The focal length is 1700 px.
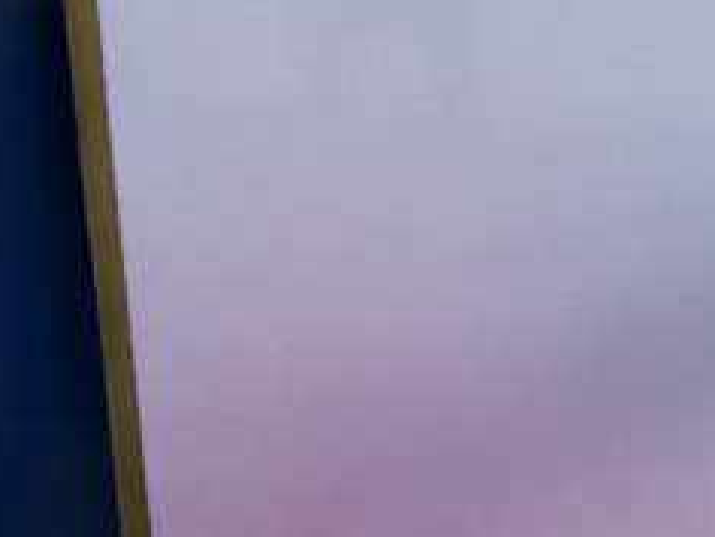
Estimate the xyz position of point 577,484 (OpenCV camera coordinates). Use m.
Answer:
(0.021, 0.021, 0.162)

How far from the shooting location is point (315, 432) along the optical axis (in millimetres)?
162

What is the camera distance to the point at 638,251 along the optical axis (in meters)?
0.155

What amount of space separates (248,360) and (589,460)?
0.034 metres

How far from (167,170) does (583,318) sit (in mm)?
41

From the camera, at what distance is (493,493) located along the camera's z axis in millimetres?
163

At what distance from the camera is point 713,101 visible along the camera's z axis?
150 millimetres

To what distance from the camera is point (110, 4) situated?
151 mm

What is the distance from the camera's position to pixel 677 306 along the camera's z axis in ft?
0.512

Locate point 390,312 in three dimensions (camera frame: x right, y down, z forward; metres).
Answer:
(0.003, 0.004, 0.158)

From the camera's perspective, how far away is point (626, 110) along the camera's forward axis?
5.95 inches

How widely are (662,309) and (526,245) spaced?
1.4cm

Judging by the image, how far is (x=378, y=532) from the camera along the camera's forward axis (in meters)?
0.165

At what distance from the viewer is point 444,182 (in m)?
0.154

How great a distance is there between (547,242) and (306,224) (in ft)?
0.073

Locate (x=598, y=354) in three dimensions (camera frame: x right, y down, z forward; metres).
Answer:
(0.023, 0.008, 0.158)
